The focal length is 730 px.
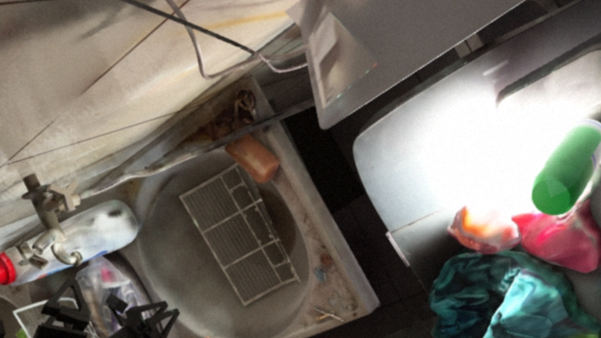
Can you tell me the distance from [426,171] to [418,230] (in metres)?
0.114

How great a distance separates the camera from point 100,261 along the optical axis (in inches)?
66.13

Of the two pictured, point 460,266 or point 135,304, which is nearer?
point 460,266

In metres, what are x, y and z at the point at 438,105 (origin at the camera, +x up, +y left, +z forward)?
(0.096, -0.208, 1.098)

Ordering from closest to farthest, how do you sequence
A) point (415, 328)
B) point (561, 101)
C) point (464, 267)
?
point (561, 101) → point (464, 267) → point (415, 328)

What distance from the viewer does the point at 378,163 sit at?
118.9cm

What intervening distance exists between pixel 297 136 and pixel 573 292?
125.8 cm

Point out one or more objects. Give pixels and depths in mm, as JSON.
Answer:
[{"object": "wall tap", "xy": [56, 240], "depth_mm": 1197}, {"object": "orange pink cloth", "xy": [469, 226], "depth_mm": 1116}, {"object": "filter", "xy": [225, 194], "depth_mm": 1663}]

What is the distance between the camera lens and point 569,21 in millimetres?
966

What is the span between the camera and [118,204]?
63.50 inches

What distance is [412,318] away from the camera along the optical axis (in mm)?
2221

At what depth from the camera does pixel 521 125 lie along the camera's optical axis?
1.055m

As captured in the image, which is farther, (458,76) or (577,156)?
(458,76)

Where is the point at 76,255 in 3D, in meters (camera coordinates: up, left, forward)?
(-0.144, 0.376, 1.220)

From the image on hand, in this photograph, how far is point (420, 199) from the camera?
1188 millimetres

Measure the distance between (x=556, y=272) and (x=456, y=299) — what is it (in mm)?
160

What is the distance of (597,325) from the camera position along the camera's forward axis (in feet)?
3.633

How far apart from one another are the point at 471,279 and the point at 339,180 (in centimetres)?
119.2
